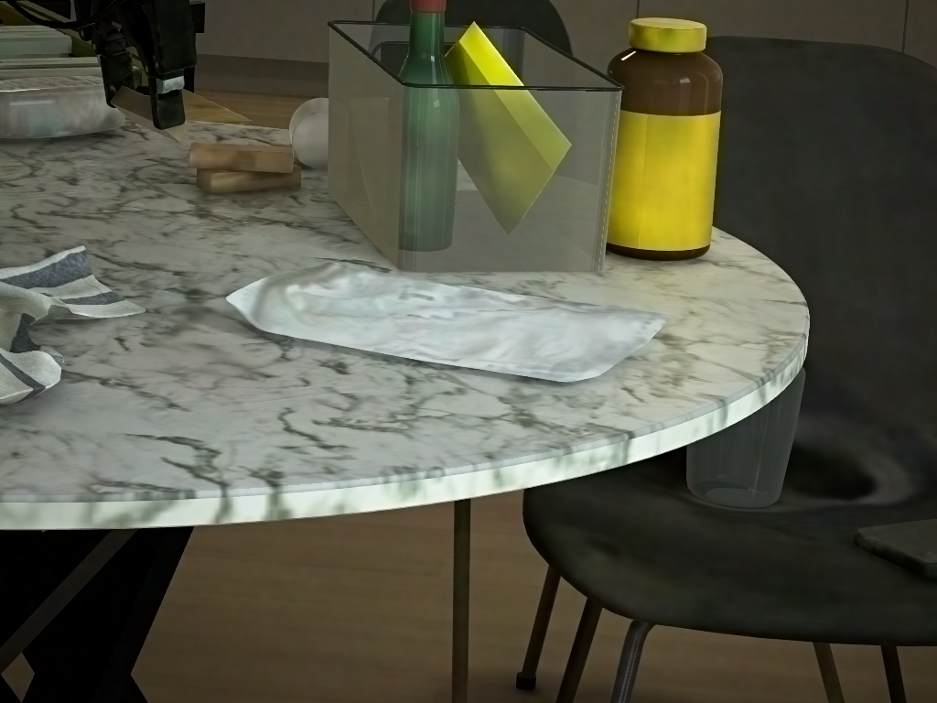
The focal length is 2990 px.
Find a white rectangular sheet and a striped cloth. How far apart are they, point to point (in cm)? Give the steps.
White rectangular sheet: at (457, 331), depth ≈ 179.8 cm
Striped cloth: at (29, 293), depth ≈ 177.6 cm
Offset across the image ≈ 25.5 cm
Depth offset = 179.8 − 177.6 = 2.2 cm
Straight-line distance = √(offset across the image² + depth offset²) = √(25.5² + 2.2²) = 25.6 cm
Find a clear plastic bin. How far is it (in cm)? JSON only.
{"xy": [451, 200], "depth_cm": 196.8}
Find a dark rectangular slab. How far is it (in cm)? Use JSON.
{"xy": [899, 550], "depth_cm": 232.9}
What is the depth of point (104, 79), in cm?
210.7
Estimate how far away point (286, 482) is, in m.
1.51
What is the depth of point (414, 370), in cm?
173.5
